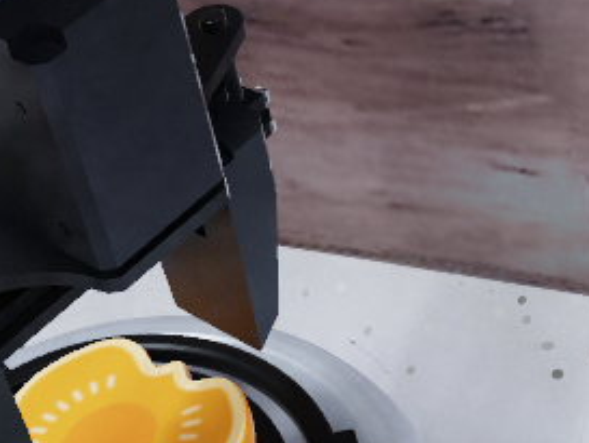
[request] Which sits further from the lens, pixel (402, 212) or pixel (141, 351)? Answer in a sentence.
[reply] Of the pair pixel (141, 351) and pixel (402, 212), the one farther out is pixel (402, 212).
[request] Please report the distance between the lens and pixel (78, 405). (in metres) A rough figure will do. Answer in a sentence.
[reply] The depth of pixel (78, 405) is 0.34 meters.
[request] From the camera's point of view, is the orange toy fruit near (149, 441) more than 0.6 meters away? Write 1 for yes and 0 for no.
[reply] 0
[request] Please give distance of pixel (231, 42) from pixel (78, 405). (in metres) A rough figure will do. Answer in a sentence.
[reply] A string stretched from pixel (231, 42) to pixel (78, 405) would measure 0.10 meters.
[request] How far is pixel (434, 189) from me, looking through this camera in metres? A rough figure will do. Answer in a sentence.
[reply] By my estimate, pixel (434, 189) is 0.40 meters from the camera.
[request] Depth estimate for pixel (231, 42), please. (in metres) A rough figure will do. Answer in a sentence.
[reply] Pixel (231, 42) lies at roughly 0.29 meters from the camera.
